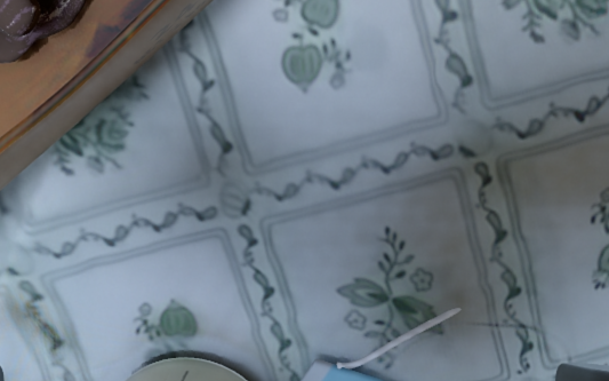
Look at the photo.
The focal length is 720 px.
Range to pixel (x=32, y=357)? Reply in plain English. Around 28.4 centimeters.
Work out how far pixel (x=312, y=198) is from the camera's viewpoint. Reply in plain English. The depth is 25.7 centimeters.
How far back from the lens is pixel (x=122, y=69)? Reply in plain English. Pixel (x=122, y=69) sits about 23.2 centimeters away.
Looking at this photo, what's the depth of pixel (x=238, y=145)? Reply in plain English. It's 25.9 centimeters away.
Taking depth into account, what's the distance between pixel (x=181, y=47) and pixel (x=585, y=32)? Reply in plain English. It's about 13.8 centimeters.
